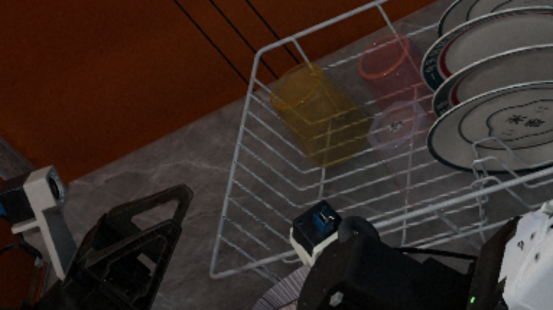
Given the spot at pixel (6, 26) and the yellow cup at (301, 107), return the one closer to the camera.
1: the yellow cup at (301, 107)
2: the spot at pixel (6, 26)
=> 1: the yellow cup at (301, 107)
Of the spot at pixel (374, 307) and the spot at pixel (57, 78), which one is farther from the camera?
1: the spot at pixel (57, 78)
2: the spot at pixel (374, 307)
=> 1: the spot at pixel (57, 78)
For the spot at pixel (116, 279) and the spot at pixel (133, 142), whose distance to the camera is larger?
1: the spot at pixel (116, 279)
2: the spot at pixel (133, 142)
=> 2: the spot at pixel (133, 142)
